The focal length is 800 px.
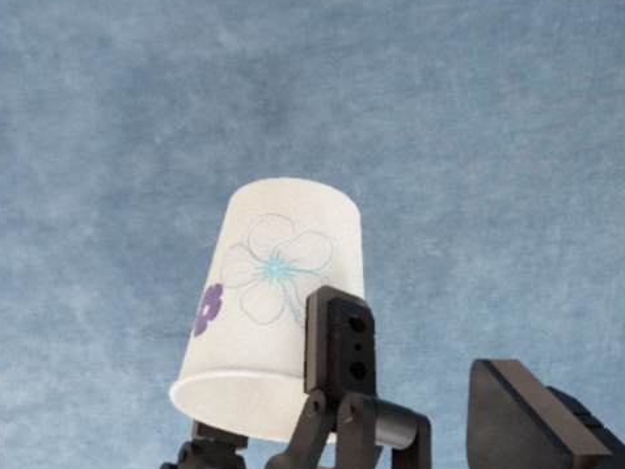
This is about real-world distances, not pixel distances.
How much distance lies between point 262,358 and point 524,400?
143 millimetres

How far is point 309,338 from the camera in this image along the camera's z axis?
0.263 meters

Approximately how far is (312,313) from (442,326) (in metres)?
0.239

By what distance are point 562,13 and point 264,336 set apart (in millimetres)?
223

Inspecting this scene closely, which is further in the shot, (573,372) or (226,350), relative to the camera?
(573,372)

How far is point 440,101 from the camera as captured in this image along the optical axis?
0.407m

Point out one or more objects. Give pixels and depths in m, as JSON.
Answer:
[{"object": "paper cup", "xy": [252, 320], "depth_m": 0.270}]

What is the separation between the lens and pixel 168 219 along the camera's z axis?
43.4 cm

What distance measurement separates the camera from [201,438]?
0.313 m

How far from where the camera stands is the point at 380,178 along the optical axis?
43.0cm

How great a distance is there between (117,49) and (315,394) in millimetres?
211

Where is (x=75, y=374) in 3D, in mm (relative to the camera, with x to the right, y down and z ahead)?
(-151, 89, 496)

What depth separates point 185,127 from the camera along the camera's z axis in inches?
15.85

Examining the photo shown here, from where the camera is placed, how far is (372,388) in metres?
0.255

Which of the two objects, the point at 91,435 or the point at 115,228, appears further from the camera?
the point at 91,435

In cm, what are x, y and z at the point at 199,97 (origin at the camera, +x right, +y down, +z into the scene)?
(-5.6, -6.8, 39.4)

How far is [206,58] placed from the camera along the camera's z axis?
1.254 feet

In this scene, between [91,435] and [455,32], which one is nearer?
[455,32]
